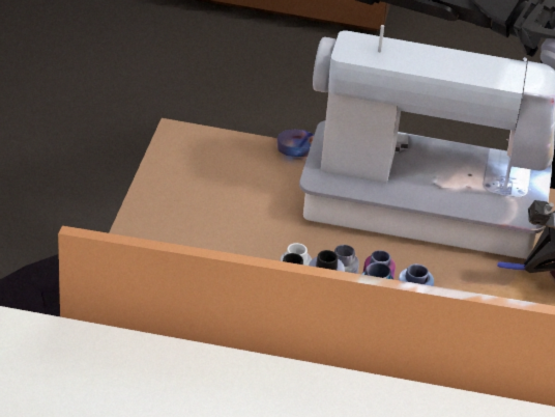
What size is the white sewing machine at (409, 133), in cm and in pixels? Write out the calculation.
Actual size ≈ 33.8 cm
Endpoints: (326, 119), (552, 159)
Apparent size = √((552 - 326)² + (159 - 119)²) = 230 px
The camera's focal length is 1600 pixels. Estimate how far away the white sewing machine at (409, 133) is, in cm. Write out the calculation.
Distance from the camera = focal length · actual size / apparent size = 1600 · 33.8 / 230 = 235.1 cm
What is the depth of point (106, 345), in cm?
210.9
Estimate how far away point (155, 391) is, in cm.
205.4
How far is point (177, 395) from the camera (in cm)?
205.3
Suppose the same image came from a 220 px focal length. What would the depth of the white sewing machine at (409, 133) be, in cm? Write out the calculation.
Distance from the camera = focal length · actual size / apparent size = 220 · 33.8 / 230 = 32.3 cm
